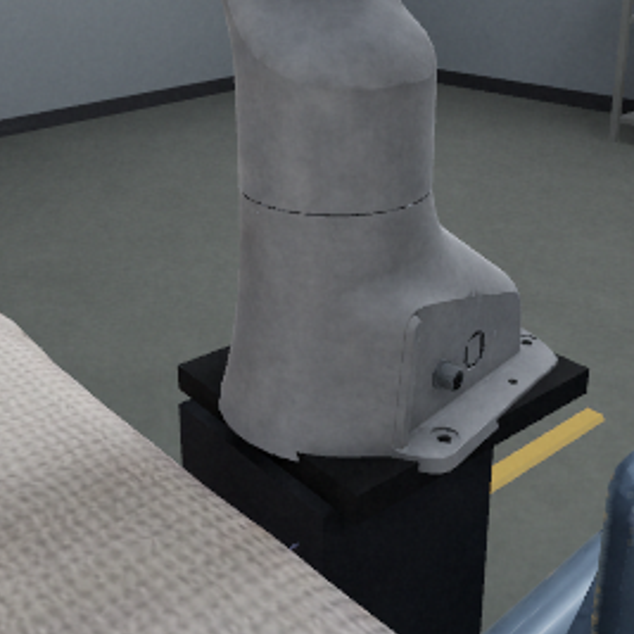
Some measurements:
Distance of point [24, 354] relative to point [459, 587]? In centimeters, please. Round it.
roughly 33 centimeters
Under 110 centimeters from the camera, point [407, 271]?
yes
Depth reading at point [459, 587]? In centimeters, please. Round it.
roughly 60 centimeters
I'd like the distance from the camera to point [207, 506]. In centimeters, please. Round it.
roughly 49 centimeters
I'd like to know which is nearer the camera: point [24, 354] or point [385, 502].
point [385, 502]
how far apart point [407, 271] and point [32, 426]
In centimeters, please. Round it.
roughly 25 centimeters
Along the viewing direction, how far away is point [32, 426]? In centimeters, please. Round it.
roughly 55 centimeters
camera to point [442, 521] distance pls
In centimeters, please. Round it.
roughly 57 centimeters
